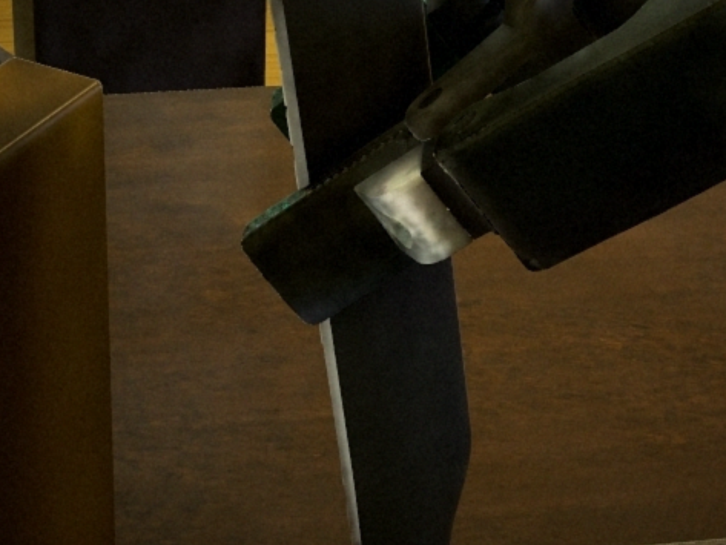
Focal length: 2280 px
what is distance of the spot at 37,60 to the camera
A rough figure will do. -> It's about 97 cm away.
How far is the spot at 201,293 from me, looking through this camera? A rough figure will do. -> I'd estimate 62 cm.
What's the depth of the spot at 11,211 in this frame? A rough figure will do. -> Somewhere near 20 cm.
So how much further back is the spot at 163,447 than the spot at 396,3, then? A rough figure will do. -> Around 16 cm deeper.
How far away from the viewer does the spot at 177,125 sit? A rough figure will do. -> 71 cm or so.
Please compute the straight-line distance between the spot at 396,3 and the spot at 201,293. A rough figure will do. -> About 24 cm, straight-line.
